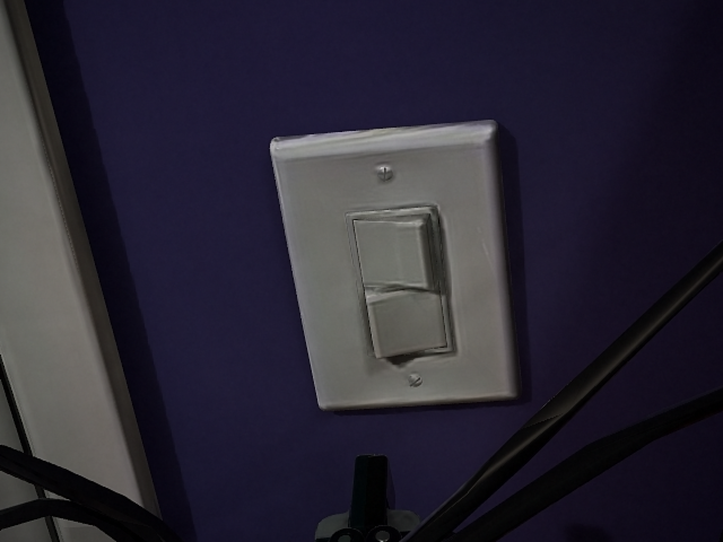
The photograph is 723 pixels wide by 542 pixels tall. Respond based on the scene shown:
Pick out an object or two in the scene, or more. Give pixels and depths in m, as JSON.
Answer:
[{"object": "light switch", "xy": [444, 162], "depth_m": 0.575}]

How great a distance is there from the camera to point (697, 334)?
2.051 feet

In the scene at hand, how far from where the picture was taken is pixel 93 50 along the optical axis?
1.862 feet

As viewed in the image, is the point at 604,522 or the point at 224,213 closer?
the point at 224,213

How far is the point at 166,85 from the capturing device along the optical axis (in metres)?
0.57

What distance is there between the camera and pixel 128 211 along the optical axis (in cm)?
60.6

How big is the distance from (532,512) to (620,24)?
10.94 inches

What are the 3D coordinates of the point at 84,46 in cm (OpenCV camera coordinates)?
(-9.6, -7.8, 56.7)

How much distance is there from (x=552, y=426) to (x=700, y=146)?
11.00 inches

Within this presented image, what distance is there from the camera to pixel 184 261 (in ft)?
2.03

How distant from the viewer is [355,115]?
0.58 meters

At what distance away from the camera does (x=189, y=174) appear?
59.5 cm

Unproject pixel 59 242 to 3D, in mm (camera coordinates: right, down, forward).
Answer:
(-109, -10, 592)

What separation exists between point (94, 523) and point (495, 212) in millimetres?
232

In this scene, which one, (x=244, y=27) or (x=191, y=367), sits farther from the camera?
(x=191, y=367)

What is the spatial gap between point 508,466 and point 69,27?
0.994ft

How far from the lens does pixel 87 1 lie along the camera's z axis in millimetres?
557

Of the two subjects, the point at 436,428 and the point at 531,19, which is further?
the point at 436,428
